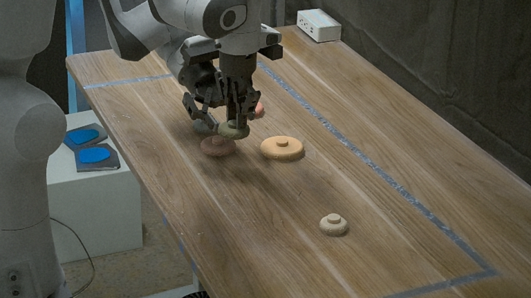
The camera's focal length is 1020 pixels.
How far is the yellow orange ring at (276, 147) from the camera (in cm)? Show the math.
Actual size ≈ 9.5 cm
Opposite edges: (259, 148), (304, 148)
Size in the image = 304 − 259 = 45 px
Depth = focal length × actual size / size in the image = 1020 × 9.5 / 45 = 215.3 cm
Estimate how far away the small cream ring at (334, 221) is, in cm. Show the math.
Actual size ≈ 4.1 cm
Opposite edges: (325, 232), (341, 217)
Size in the image = √((341 − 325)² + (232 − 217)²) = 22 px
Depth = focal length × actual size / size in the image = 1020 × 4.1 / 22 = 190.1 cm
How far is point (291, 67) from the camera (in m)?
2.634
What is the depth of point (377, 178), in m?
2.124
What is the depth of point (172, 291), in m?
3.174
